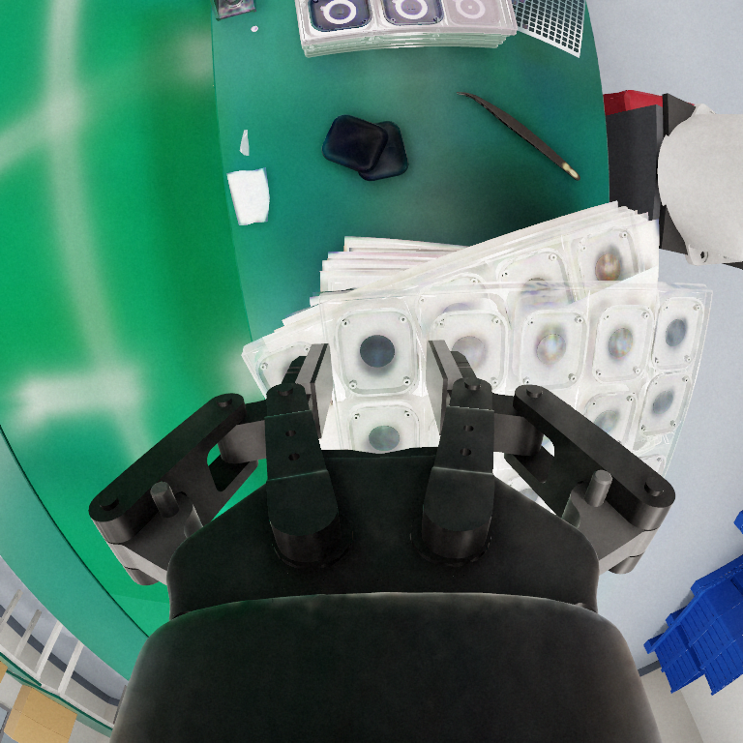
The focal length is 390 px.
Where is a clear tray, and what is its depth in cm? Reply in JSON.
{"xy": [460, 37], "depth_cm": 21.6}
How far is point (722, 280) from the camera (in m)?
1.042
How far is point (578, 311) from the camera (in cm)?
15.7
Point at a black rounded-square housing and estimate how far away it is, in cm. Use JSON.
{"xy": [341, 148], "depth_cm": 26.4}
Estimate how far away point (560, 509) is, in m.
0.092
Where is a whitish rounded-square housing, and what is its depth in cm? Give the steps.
Position in the image: (373, 355)
Edge pixels: (336, 354), (416, 349)
Apparent span = sqrt((416 - 336)**2 + (354 - 349)**2) = 80 px
Physical span ~ 3.5 cm
Depth = focal length * physical span / apparent span = 390 * 3.5 / 80 = 17.1 cm
